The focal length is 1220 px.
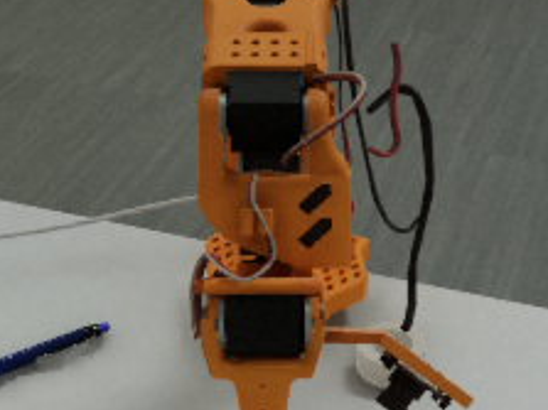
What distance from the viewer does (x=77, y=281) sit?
0.835 m

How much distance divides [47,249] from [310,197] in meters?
0.407

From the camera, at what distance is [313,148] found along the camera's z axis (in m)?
0.500

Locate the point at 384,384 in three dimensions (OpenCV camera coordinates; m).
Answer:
(0.067, 0.109, 0.736)

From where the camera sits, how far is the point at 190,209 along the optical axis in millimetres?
2240

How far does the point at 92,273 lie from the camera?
841 millimetres

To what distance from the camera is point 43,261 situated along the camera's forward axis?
2.802ft

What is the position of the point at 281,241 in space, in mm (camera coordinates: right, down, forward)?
(3, 15, 495)

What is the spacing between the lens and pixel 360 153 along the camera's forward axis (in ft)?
7.896

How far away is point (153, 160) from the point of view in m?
2.386

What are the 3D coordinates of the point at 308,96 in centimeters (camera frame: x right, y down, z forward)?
(1.4, -4.4, 50.3)

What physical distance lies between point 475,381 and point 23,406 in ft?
0.892

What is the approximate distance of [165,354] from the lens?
76.9 centimetres

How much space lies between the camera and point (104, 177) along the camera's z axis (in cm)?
233.4

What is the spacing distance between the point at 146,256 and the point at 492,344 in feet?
0.818
